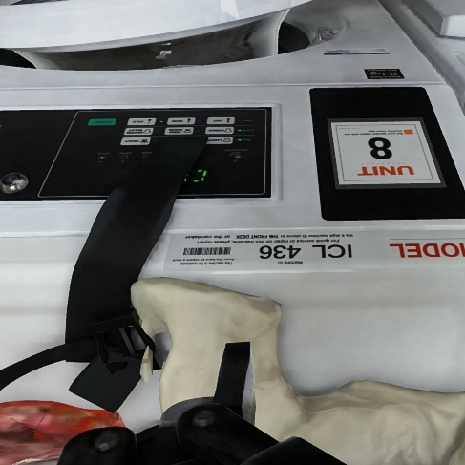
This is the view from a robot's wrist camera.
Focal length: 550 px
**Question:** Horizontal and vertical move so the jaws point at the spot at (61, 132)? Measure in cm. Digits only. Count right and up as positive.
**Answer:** -21.7, 4.3

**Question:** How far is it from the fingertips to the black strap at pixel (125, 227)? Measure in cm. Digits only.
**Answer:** 25.5

